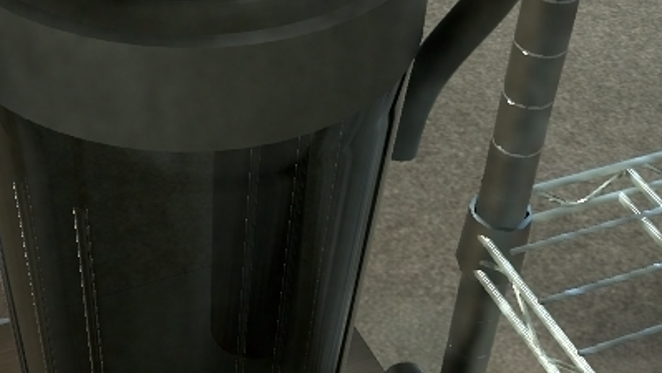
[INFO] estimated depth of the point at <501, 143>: 54.5 cm.
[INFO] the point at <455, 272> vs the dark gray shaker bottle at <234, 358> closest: The dark gray shaker bottle at <234, 358>.
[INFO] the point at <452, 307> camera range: 143.5 cm.
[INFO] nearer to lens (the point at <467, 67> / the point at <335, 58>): The point at <335, 58>.
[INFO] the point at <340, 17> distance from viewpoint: 21.2 cm.
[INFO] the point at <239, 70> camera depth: 20.7 cm.
